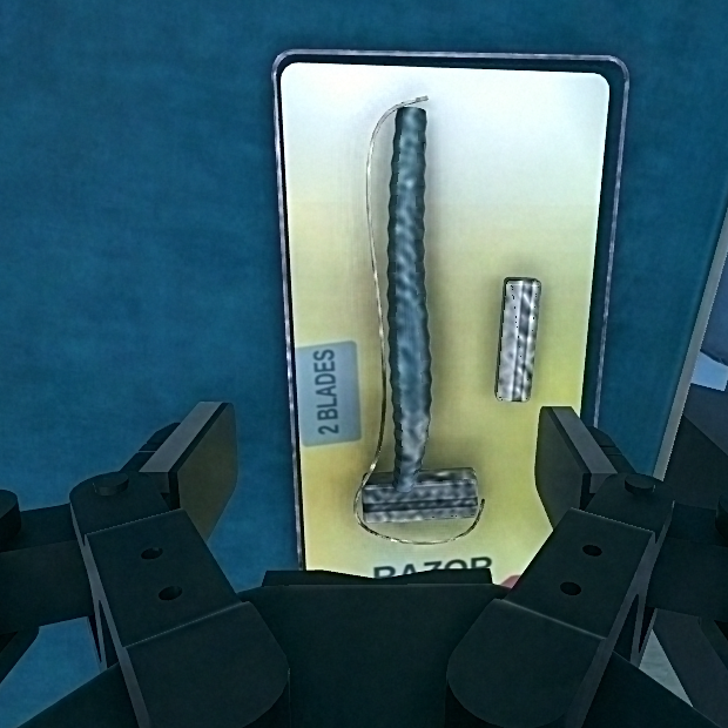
* **the spot at x=372, y=253 z distance from camera:** 17.6 centimetres
* **measured depth of the spot at x=300, y=267:** 19.2 centimetres
* **the spot at x=206, y=567 camera distance:** 8.0 centimetres
